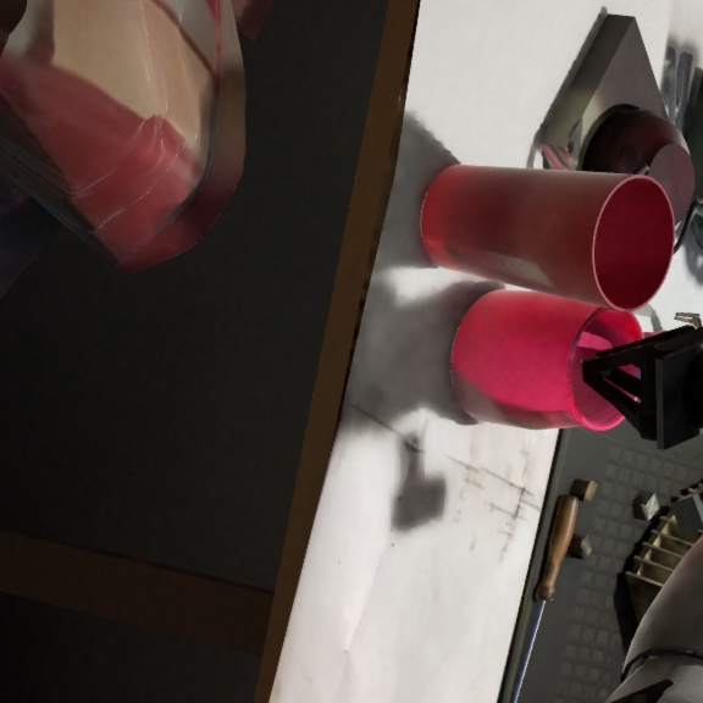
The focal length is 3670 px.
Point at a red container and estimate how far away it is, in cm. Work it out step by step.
Pixel: (511, 239)
Edge pixels: (421, 230), (674, 245)
Size in the image = √((674 − 421)² + (245 − 230)²) = 253 px
True size ≈ 18.1 cm
Distance = focal length × true size ÷ size in the image = 3670 × 18.1 ÷ 253 = 262.6 cm
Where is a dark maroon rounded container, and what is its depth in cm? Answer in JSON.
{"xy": [591, 138], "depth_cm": 271.6}
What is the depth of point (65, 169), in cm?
240.9
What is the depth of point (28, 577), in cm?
279.0
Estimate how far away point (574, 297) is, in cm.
254.6
